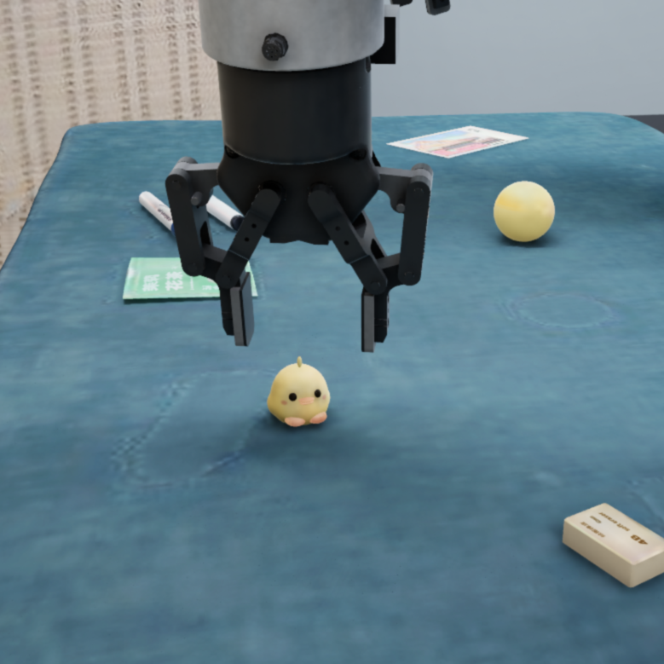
Distance from the rectangular picture card at x=466, y=141 to the small yellow toy at x=306, y=387? Tell me briefly.
Answer:
It's about 28.4 inches.
What's the range from the camera to the small yellow toy at x=306, y=387? Tell me briefly.
Answer:
About 24.4 inches.
Tell me how far it is between the cream eraser block at x=601, y=541 and the yellow ball at x=519, y=219. Tell me briefly.
Answer:
Close to 18.0 inches.
Is it pixel x=267, y=346 or the cream eraser block at x=601, y=541 that's closer to the camera? Tell me briefly.
Answer:
Closer: the cream eraser block at x=601, y=541
